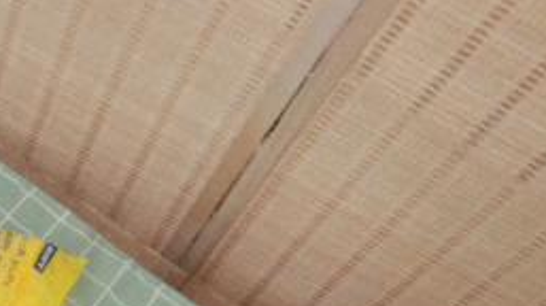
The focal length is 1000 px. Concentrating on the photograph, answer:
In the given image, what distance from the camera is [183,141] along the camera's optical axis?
3.755 ft

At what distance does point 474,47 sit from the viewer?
0.92 m

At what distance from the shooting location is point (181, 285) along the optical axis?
1.35 metres

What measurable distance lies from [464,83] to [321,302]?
0.43 m

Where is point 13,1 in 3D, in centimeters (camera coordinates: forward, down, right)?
(107.1, -16.5, -28.2)

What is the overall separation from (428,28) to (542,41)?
100 millimetres

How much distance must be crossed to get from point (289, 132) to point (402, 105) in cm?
13.4

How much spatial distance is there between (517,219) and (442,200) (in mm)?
77

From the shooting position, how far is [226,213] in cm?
120.9

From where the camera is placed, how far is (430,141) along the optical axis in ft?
3.36

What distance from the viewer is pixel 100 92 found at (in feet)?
3.71

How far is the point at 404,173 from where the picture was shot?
1.07m

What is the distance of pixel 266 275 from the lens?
1282 mm

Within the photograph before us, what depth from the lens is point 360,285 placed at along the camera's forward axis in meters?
1.24

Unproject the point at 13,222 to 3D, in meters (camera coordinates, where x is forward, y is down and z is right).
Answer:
(1.124, 0.078, -0.293)

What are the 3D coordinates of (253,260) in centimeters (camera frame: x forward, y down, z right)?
(126.7, 13.4, -2.5)
